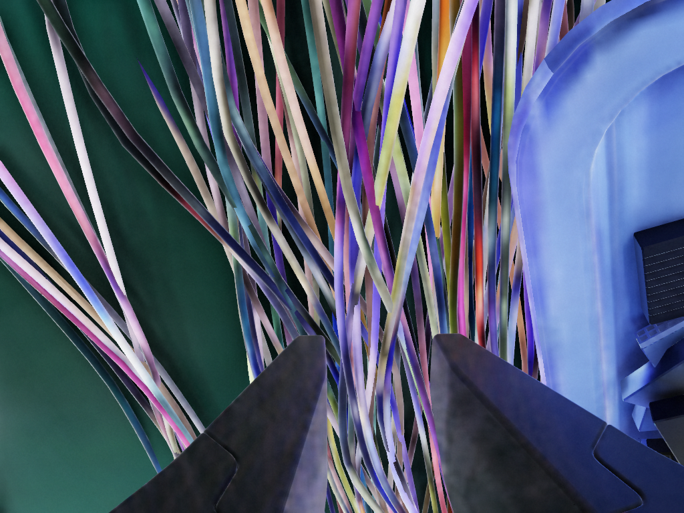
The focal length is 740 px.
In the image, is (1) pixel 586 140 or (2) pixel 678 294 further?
(2) pixel 678 294

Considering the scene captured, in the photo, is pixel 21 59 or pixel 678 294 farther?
pixel 678 294

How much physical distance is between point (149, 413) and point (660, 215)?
115 millimetres

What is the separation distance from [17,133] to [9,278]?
0.033 meters

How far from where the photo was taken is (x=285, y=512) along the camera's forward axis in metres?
0.063

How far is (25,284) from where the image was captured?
13.9 centimetres

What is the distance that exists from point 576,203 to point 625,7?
1.10 inches

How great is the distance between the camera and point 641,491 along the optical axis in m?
0.063

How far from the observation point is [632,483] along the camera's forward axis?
6.5cm

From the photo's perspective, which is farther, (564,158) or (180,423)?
(180,423)

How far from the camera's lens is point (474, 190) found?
0.116m

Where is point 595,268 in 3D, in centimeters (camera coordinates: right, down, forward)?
(3.9, 0.2, 11.5)

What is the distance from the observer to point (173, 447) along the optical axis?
0.172 m

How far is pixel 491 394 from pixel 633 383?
8.5cm

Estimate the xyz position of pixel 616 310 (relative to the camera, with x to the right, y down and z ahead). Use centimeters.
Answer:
(5.6, 1.1, 15.1)

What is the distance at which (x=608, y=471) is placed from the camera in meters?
0.067

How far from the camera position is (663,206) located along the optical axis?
0.136 meters

